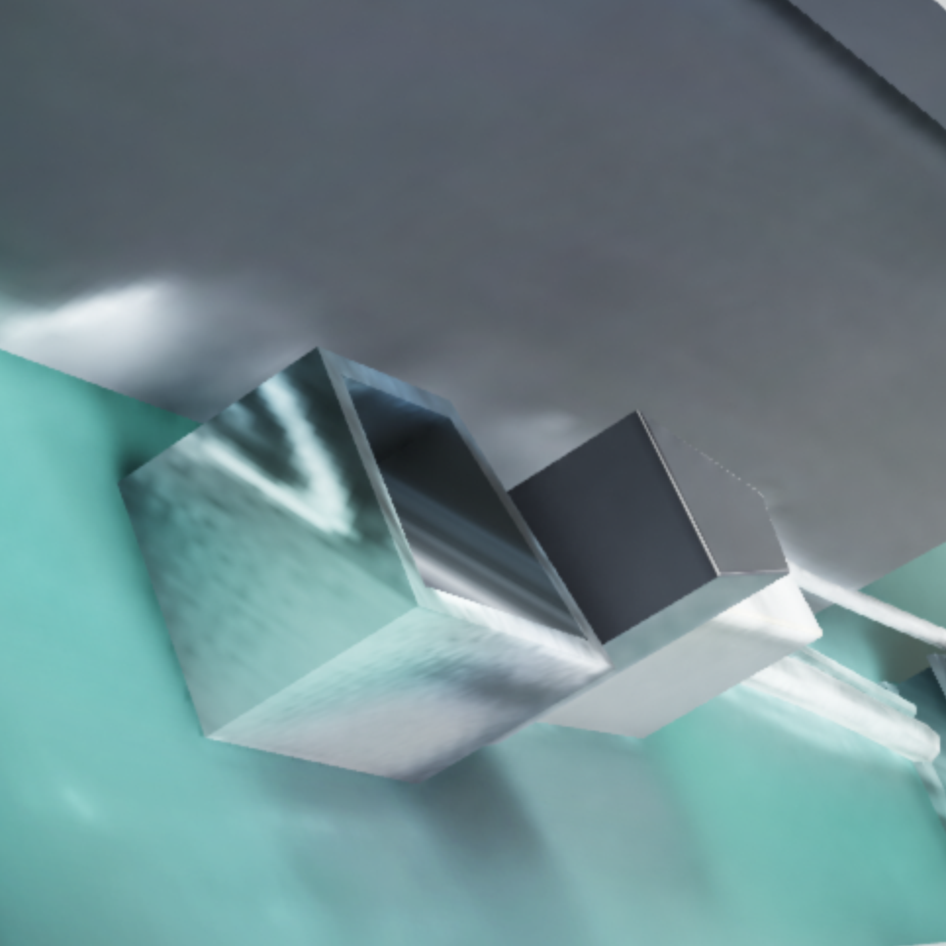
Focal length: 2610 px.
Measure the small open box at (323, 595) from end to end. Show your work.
Actual size ≈ 7.6 cm
Edges: (186, 681), (503, 484)
Apparent size = √((503 - 186)² + (681 - 484)²) = 373 px
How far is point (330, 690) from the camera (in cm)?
48.7
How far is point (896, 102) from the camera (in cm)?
52.5
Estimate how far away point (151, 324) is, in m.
0.508
